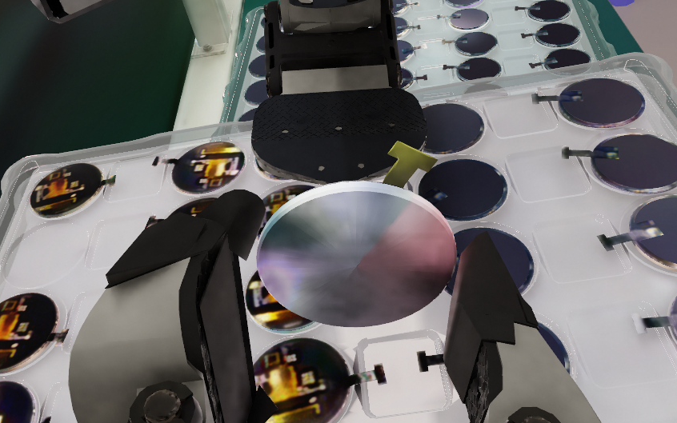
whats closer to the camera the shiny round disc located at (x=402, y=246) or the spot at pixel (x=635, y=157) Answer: The shiny round disc located at (x=402, y=246).
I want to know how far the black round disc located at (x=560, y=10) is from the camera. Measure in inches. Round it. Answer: 27in.
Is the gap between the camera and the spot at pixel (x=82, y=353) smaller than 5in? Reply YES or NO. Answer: YES.
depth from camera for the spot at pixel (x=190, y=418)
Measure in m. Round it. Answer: 0.08m.
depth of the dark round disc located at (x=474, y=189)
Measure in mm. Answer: 311mm.
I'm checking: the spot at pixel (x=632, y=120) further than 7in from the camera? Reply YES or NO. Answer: YES.
